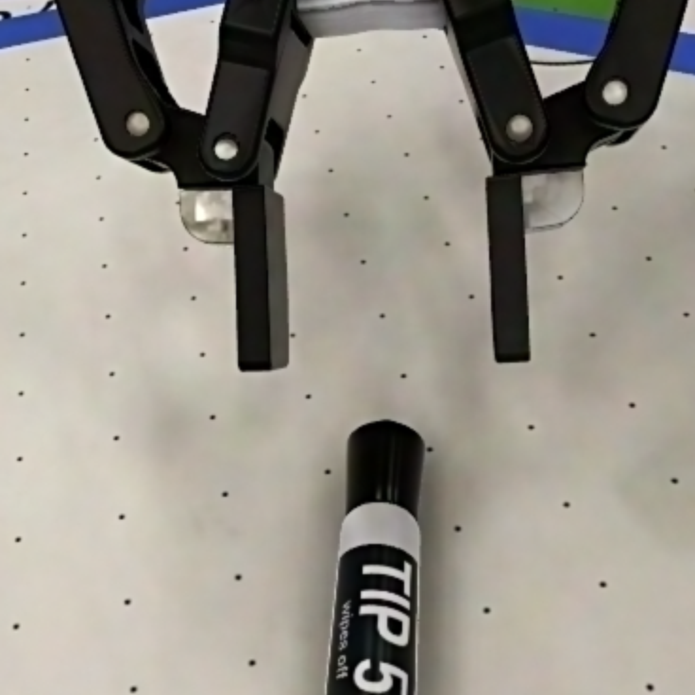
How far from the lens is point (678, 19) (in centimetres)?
22.0

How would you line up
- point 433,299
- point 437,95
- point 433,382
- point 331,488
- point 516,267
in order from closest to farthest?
point 516,267 → point 331,488 → point 433,382 → point 433,299 → point 437,95

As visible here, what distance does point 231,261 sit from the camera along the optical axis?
0.346 metres

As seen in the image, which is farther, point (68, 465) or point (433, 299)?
point (433, 299)

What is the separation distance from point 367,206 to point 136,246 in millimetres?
73

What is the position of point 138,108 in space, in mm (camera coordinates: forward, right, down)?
(233, -42, -48)

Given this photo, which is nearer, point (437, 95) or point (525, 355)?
point (525, 355)

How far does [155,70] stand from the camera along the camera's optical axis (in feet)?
0.838

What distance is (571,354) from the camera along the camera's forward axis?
0.300 metres

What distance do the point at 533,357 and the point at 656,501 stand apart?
0.180 feet

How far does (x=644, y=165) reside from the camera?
14.15 inches

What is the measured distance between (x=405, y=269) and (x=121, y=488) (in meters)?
0.106

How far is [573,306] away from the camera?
31.4 centimetres

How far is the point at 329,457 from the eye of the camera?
0.282 metres

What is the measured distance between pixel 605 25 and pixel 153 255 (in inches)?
7.59

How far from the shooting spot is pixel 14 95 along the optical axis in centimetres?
44.1

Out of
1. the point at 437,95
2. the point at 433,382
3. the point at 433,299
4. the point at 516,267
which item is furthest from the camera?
the point at 437,95

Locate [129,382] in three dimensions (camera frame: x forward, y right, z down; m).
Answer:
(0.311, -0.059, 0.009)

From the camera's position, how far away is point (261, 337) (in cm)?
23.4

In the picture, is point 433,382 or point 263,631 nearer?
point 263,631

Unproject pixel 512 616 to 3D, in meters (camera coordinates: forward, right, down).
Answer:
(0.243, 0.035, 0.057)

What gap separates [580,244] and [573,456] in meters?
0.082

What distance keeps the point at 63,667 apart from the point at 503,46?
0.158 metres
